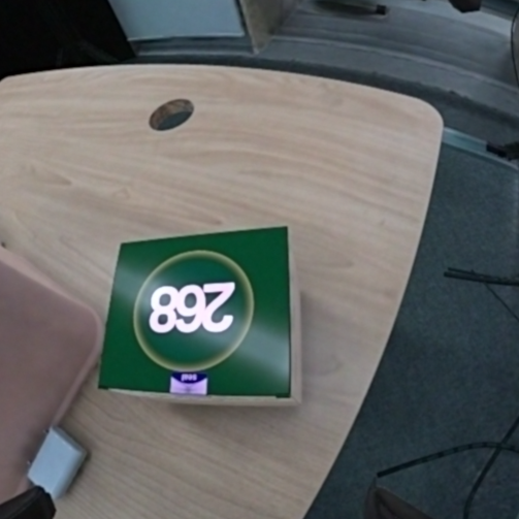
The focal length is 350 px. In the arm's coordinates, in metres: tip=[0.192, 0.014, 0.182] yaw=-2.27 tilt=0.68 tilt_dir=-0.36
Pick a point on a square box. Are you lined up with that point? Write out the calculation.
Square box: pixel (176, 293)
Spot straight below the gripper: (265, 470)
Error right in the image ~ -0.026 m
Error up in the image ~ 0.082 m
Image right, in the arm's axes = (cos(yaw), sin(yaw)) = (cos(-2.27), sin(-2.27)) = (-0.644, -0.765)
Image up, in the arm's axes = (-sin(yaw), cos(yaw)) = (0.765, -0.644)
Move = error right * image right + error up * image up = -0.026 * (-0.644, -0.765) + 0.082 * (0.765, -0.644) = (0.079, -0.033) m
New position = tip + move = (0.192, 0.014) + (0.079, -0.033) = (0.271, -0.019) m
Distance to move = sqrt(0.079**2 + (-0.033)**2) = 0.086 m
Lined up (within 0.02 m)? 0.086 >= 0.02, so no
